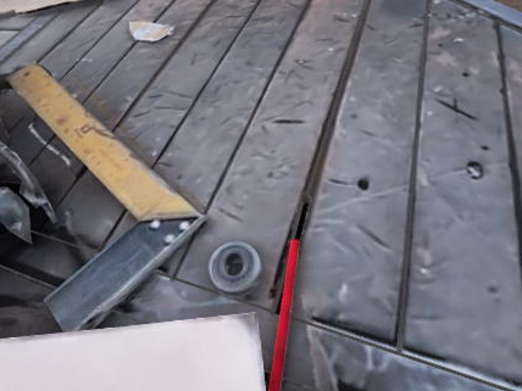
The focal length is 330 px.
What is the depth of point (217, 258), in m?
0.25
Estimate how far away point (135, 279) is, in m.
0.25
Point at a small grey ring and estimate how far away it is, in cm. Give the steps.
Pixel: (249, 269)
Edges: (215, 288), (254, 249)
Apparent size = √((254 - 215)² + (288 - 249)²) = 55 px
Actual size ≈ 3.9 cm
Distance from the camera = focal length · actual size / apparent size = 330 · 3.9 / 55 = 23.4 cm
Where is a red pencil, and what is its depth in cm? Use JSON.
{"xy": [288, 284], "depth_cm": 23.1}
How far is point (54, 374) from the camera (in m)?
0.14
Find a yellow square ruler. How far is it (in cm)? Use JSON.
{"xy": [162, 232], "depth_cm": 26.5}
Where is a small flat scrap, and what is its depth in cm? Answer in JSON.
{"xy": [153, 34], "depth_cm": 47.2}
